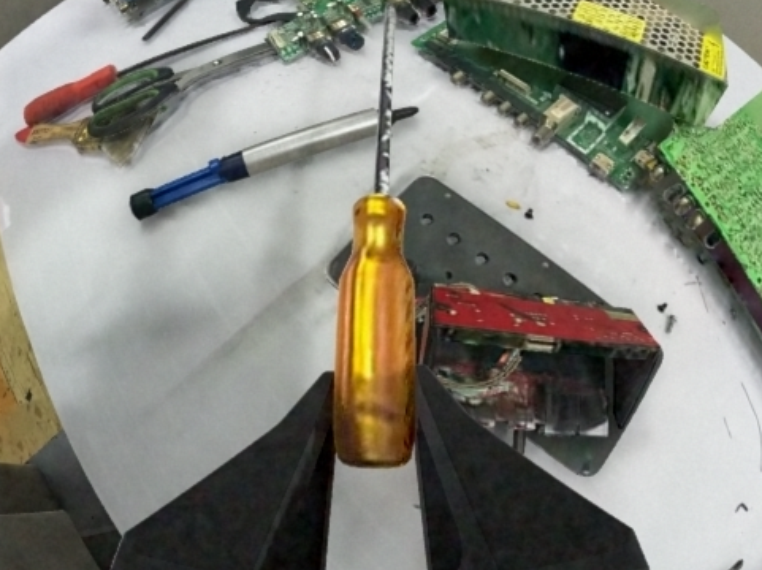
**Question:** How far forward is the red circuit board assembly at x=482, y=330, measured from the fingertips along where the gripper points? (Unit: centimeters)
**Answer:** The along-axis distance from the fingertips to the red circuit board assembly at x=482, y=330 works out to 3.2cm.

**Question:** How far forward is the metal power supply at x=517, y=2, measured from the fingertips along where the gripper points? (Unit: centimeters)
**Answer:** The along-axis distance from the fingertips to the metal power supply at x=517, y=2 works out to 15.8cm.

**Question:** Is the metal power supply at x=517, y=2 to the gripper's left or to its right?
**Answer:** Compared with the jaws, the metal power supply at x=517, y=2 is off to the right.

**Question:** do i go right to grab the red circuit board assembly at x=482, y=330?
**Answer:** Yes

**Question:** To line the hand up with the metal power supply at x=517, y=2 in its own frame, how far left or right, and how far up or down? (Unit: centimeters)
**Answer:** To center the metal power supply at x=517, y=2 on the tool axis, the gripper moves 8.1cm right and 12.5cm up.

